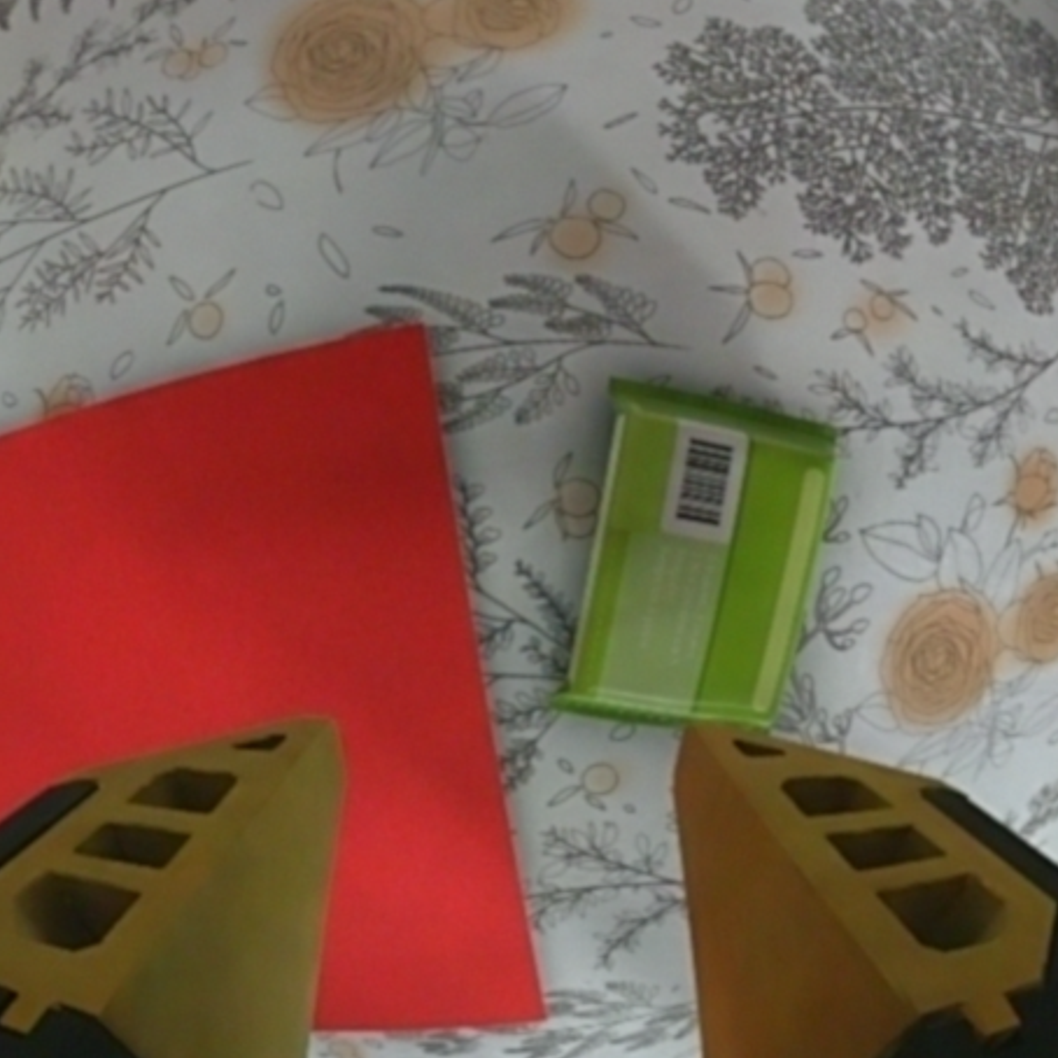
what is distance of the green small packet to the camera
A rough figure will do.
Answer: 14 centimetres
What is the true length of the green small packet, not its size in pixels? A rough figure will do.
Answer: 8 centimetres
